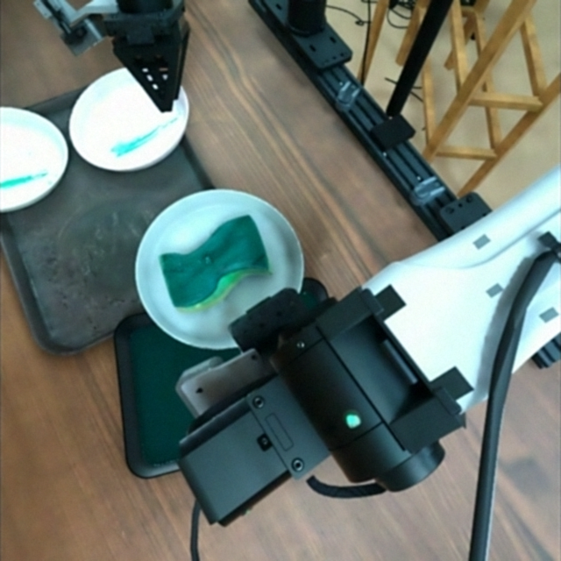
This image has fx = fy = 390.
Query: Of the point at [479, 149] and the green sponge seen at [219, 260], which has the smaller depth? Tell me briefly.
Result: The green sponge seen at [219, 260].
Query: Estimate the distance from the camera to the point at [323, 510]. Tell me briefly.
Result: 449 millimeters, roughly.
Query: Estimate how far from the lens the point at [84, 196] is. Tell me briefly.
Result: About 575 millimeters from the camera.
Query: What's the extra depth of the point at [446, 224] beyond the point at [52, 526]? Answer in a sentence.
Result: I'd say 101 millimeters.
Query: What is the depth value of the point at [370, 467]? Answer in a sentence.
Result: The depth is 157 millimeters.
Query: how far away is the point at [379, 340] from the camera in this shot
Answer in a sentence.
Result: The depth is 169 millimeters.
